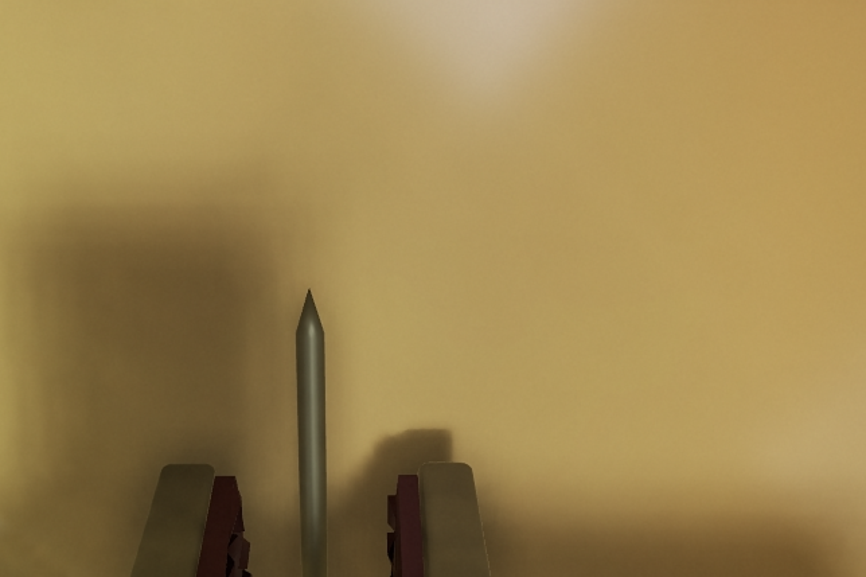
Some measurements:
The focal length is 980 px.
Tell me whether the surface at (615, 383) is left or right of the end effector. Use a full sentence.

Measured against the claw, the surface at (615, 383) lies right.

How far is the surface at (543, 518) displaced sideways from the gripper fingers? Use a full sentence.

The side-to-side move that centers the gripper on the surface at (543, 518) is 2.5 cm to the right.

How far is it, along the gripper's heading, from the fingertips to the grey nail? Use a full sentence.

The fingertips would draw even with the grey nail after a forward move of 0.6 cm.

Give me the range from the camera to the surface at (615, 383). Use a full sentence.

Measured from the camera, the surface at (615, 383) is 10.4 cm away.

Along the approach direction, how far must the gripper still advance to reach the surface at (543, 518)? Use a full sentence.

The remaining forward travel before the fingers are even with the surface at (543, 518) is 0.6 cm.

